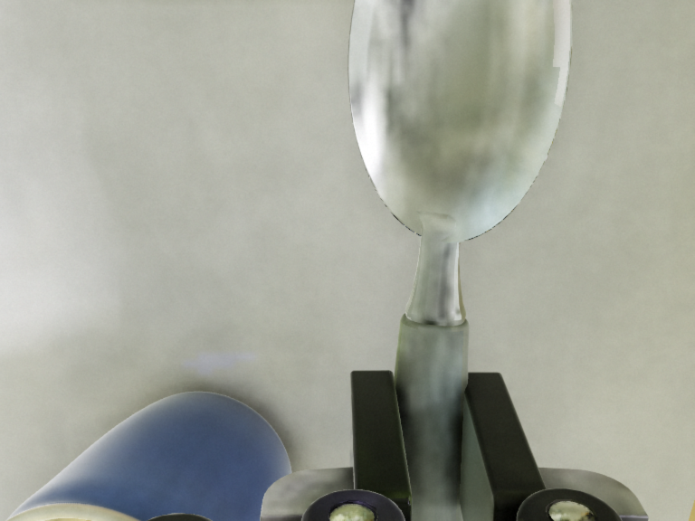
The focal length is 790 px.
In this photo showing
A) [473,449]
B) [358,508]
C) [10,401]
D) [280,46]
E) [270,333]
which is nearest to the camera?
[358,508]

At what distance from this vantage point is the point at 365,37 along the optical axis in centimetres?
11.5

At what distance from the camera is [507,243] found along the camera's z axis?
0.632 feet

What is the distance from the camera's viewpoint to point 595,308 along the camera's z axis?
0.633ft

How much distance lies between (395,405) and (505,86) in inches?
1.96

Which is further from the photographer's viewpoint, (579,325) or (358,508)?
(579,325)

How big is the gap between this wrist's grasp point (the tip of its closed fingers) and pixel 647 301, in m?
0.083

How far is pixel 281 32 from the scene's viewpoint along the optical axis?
0.617 ft

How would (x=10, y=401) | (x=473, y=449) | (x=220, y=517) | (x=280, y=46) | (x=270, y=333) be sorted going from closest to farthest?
(x=473, y=449)
(x=220, y=517)
(x=280, y=46)
(x=270, y=333)
(x=10, y=401)

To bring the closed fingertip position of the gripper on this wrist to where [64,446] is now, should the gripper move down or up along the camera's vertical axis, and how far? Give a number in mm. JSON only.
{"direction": "down", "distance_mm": 28}

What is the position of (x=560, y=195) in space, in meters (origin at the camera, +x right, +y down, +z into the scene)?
(0.051, -0.015, 0.187)

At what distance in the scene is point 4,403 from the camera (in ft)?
0.774

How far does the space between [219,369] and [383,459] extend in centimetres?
12.1

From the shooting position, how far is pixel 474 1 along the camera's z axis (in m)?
0.112

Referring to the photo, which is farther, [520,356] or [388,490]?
[520,356]

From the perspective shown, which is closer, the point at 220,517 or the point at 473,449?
the point at 473,449

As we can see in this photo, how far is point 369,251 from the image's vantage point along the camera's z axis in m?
0.200

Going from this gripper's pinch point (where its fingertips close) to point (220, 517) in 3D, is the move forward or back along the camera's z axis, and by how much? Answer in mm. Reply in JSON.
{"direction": "forward", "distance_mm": 34}

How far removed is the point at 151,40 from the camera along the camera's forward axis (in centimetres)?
19.5

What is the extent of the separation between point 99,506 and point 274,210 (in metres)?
0.083

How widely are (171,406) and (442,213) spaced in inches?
4.40

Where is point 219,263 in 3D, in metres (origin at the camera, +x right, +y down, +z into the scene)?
(-0.034, 0.001, 0.209)

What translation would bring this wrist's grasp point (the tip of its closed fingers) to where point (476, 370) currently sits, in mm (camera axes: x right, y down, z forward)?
(20, 1, 69)

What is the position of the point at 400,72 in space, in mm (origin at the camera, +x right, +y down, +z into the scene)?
(8, -28, 118)

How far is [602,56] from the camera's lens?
176 millimetres

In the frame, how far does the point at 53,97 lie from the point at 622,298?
153 millimetres

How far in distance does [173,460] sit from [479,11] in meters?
0.118
